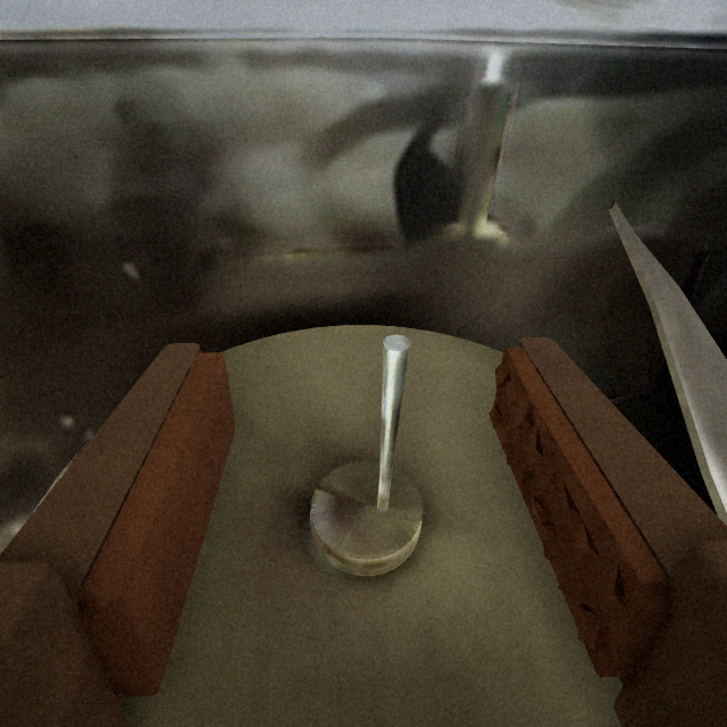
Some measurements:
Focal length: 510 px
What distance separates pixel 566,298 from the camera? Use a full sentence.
The camera sees pixel 566,298 at a depth of 138 millimeters.

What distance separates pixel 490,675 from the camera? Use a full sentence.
The camera sees pixel 490,675 at a depth of 61 millimeters.

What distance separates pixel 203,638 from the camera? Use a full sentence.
The camera sees pixel 203,638 at a depth of 64 millimeters.

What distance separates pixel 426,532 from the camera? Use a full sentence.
The camera sees pixel 426,532 at a depth of 76 millimeters.

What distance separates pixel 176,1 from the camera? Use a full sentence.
The camera sees pixel 176,1 at a depth of 87 millimeters.

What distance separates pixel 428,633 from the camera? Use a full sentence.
The camera sees pixel 428,633 at a depth of 65 millimeters.

